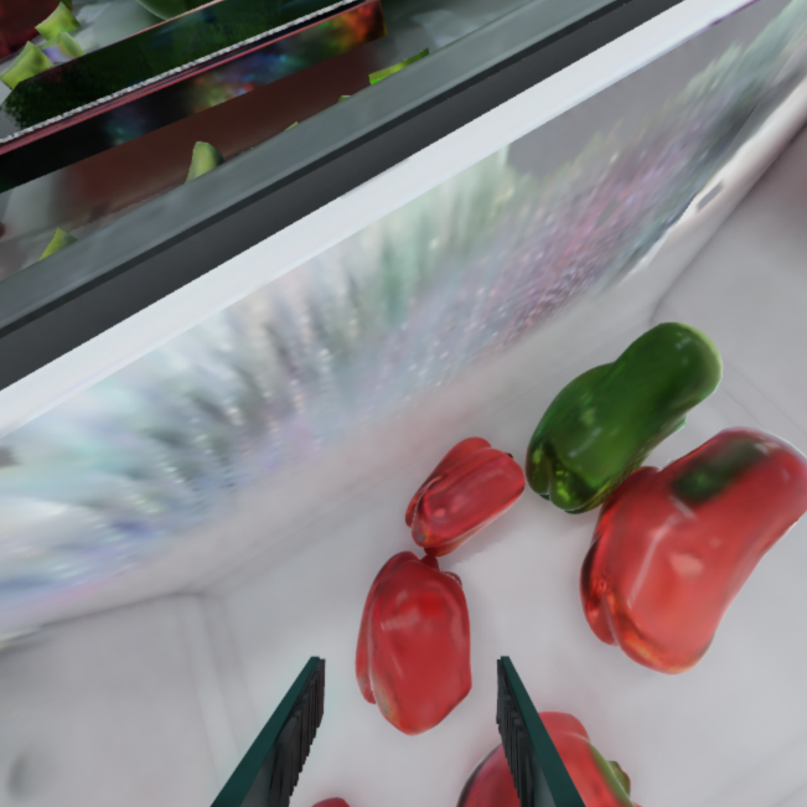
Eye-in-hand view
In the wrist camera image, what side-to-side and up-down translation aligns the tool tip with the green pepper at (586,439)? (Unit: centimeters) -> Right by 11.2 cm, up by 11.7 cm
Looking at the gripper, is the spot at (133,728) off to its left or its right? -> Left
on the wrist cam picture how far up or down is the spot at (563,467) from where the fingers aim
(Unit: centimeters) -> Up by 9.8 cm
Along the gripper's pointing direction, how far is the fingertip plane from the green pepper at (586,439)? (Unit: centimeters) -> 4.5 cm
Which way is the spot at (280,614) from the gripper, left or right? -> Left
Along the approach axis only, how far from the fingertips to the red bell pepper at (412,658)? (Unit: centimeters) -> 3.3 cm
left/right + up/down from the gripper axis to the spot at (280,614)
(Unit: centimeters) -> Left by 11.2 cm, down by 2.3 cm
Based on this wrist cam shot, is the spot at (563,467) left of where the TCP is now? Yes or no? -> No
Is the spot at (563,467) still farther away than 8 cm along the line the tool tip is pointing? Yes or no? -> No
